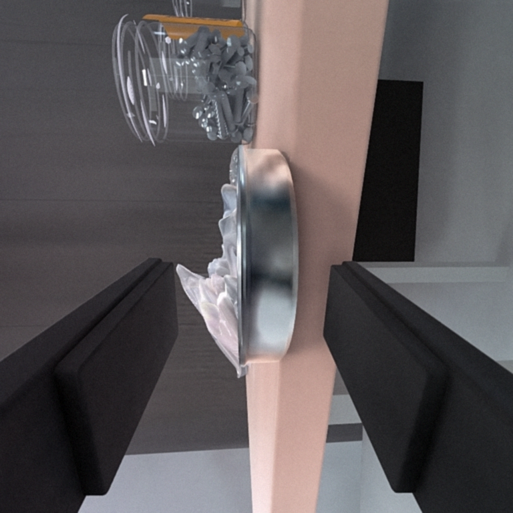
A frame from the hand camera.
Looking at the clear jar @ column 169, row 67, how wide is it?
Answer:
~9.7cm.
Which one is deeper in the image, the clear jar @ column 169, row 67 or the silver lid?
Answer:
The clear jar.
